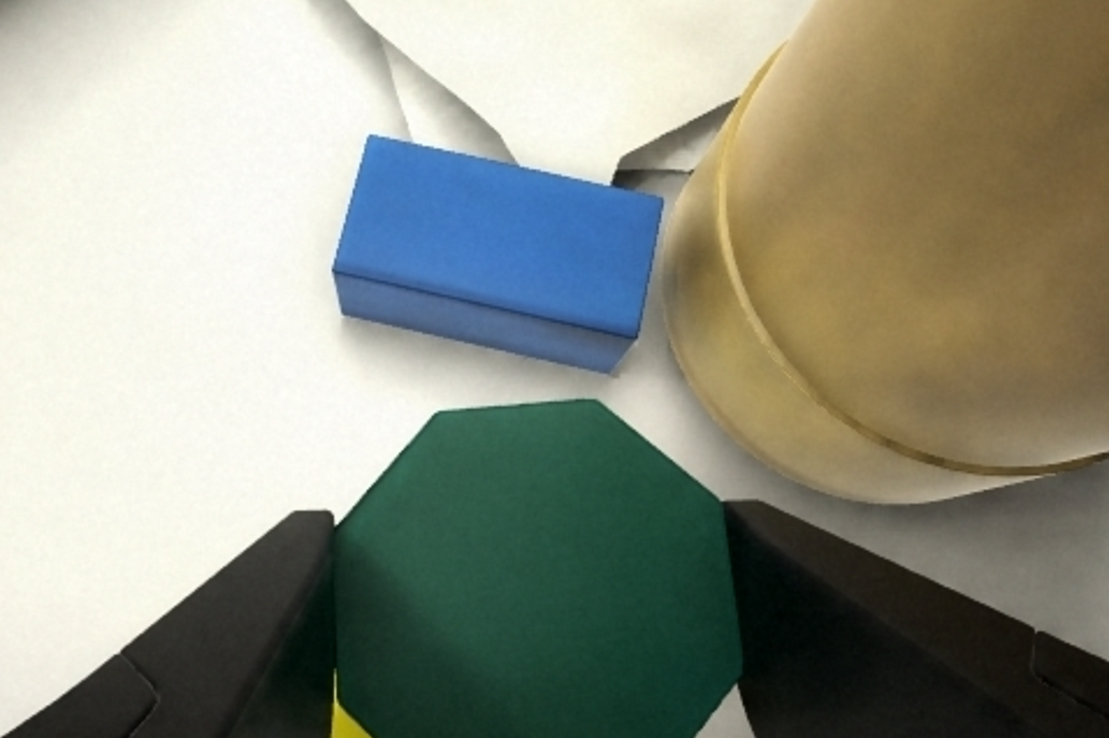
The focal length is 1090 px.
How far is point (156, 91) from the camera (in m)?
0.251
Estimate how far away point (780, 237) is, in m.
0.171
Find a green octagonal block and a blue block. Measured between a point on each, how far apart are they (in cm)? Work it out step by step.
Green octagonal block: pixel (530, 655), depth: about 10.1 cm
Blue block: pixel (544, 240), depth: about 21.1 cm
Offset in the image plane: about 5.1 cm
Depth offset = 21.1 - 10.1 = 11.0 cm
Distance = sqrt(offset in the image plane^2 + depth offset^2) = sqrt(5.1^2 + 11.0^2) = 12.1 cm
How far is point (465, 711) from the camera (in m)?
0.100
